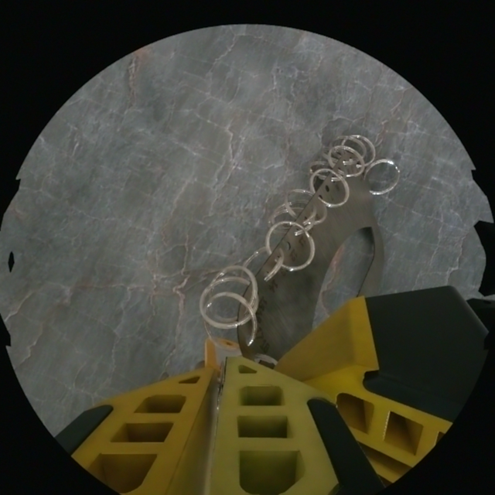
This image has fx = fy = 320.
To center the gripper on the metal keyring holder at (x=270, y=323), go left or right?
Right for the metal keyring holder.
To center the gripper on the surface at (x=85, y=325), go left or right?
Left for the surface at (x=85, y=325).
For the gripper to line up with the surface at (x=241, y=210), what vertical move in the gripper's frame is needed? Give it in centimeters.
Approximately 1.9 cm up.
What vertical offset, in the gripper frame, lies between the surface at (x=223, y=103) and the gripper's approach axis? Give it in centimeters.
Should be 8.3 cm up.
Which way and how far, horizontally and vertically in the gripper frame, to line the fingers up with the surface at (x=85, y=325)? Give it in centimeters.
The gripper should go 9.2 cm left and 4.5 cm down.
